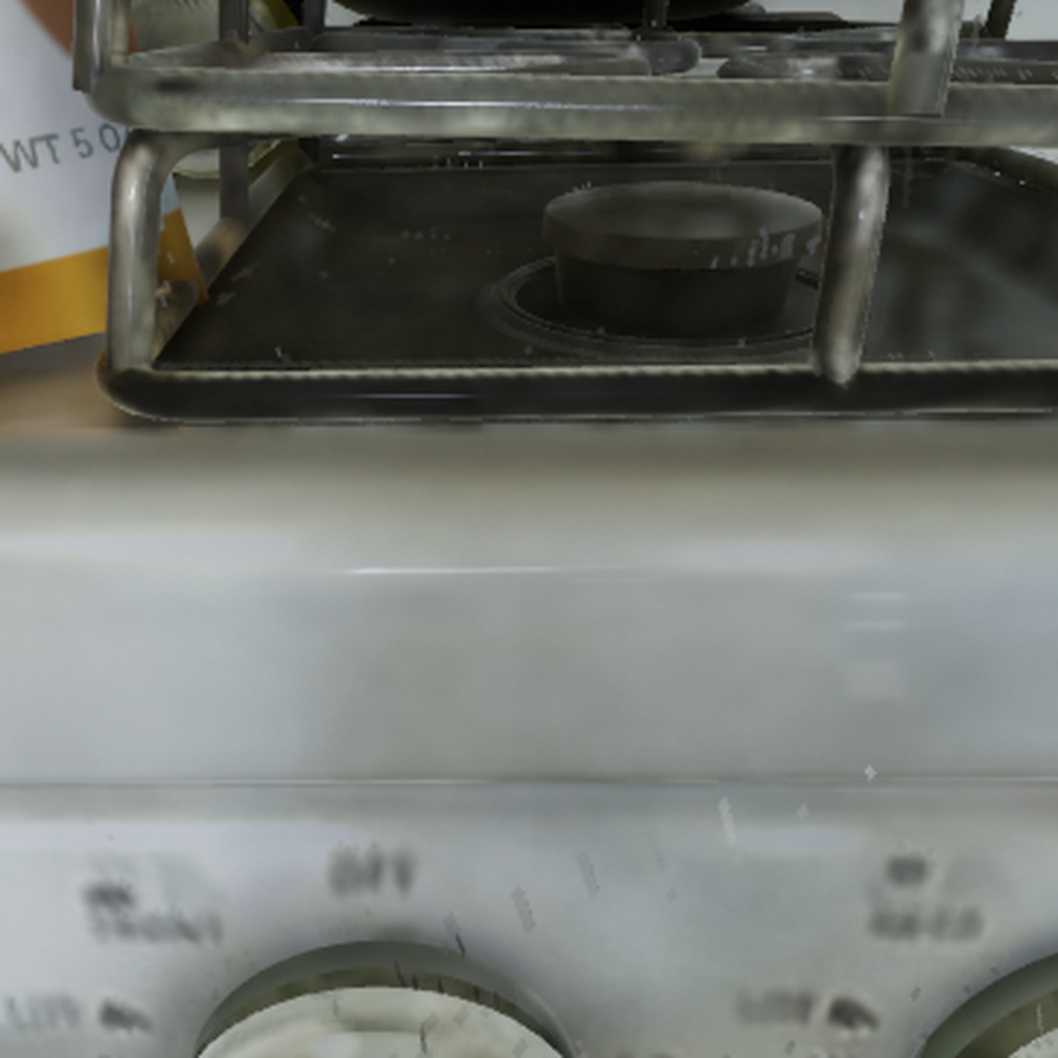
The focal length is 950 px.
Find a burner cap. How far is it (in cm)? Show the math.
Location: (618, 223)
Opposite edges: (544, 226), (820, 226)
Apparent size = 820 - 544 = 276 px
Real size: about 5.8 cm
Distance = focal length * real size / apparent size = 950 * 5.8 / 276 = 20.0 cm
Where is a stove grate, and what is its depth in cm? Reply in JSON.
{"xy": [360, 106], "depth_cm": 11.7}
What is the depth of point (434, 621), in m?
0.093
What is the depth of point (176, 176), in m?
0.307
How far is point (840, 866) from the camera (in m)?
0.106
